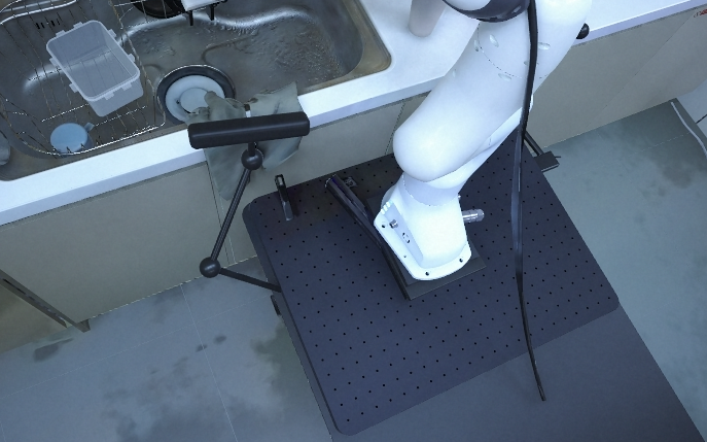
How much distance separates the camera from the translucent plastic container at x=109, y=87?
123.6 centimeters
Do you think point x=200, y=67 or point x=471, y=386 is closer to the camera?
point x=471, y=386
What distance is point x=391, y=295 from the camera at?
113.5 centimeters
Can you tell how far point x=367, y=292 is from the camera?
113.1 centimeters
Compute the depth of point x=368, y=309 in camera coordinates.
111.6 centimeters
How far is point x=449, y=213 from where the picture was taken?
105.6 centimeters
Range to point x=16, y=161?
103.7 centimeters
